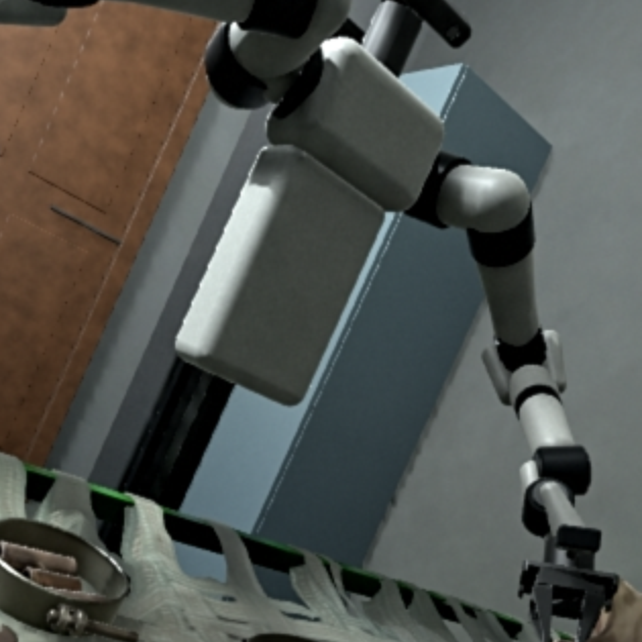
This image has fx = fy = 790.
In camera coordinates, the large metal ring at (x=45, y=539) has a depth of 0.7m.
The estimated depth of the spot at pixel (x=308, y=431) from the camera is 2.3m.
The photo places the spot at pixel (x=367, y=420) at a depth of 2.4m.
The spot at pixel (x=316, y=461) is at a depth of 2.4m.
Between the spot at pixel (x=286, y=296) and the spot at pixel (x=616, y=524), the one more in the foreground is the spot at pixel (x=286, y=296).
